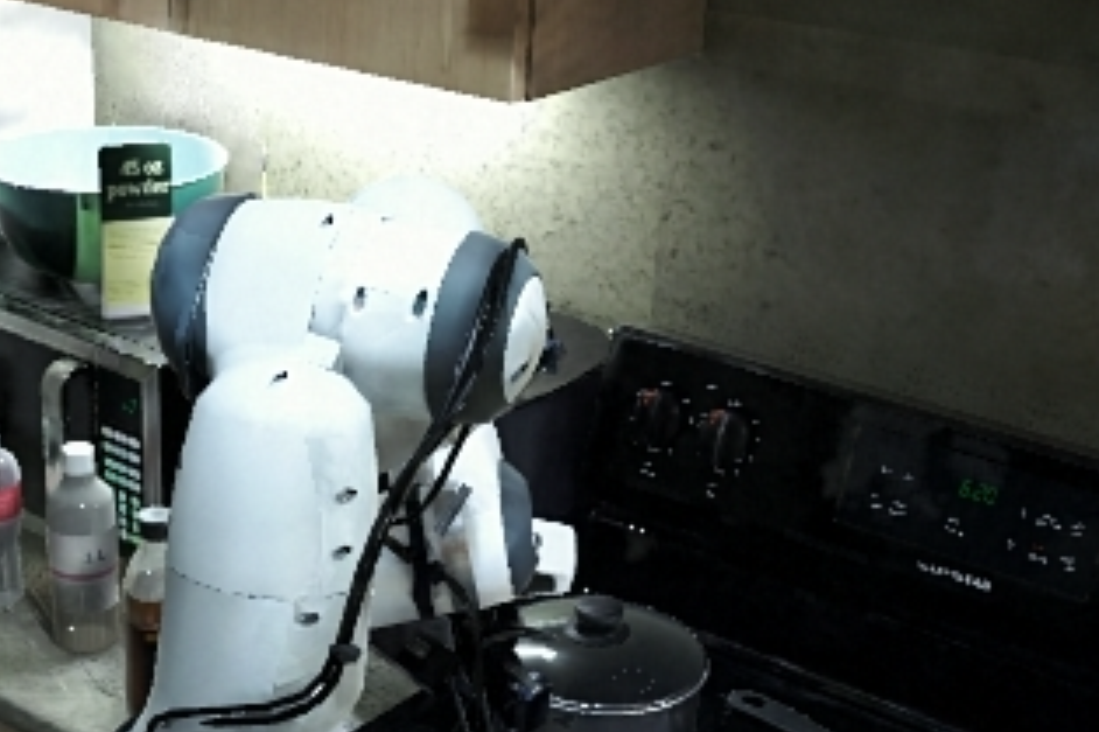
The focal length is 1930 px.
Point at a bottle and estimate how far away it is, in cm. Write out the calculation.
Location: (89, 523)
Opposite edges: (82, 442), (82, 654)
Apparent size = 654 - 442 = 212 px
Real size ~ 22.1 cm
Depth = focal length * real size / apparent size = 1930 * 22.1 / 212 = 201.2 cm
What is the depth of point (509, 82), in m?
1.620
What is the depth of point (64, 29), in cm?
235.3
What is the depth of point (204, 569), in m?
0.970
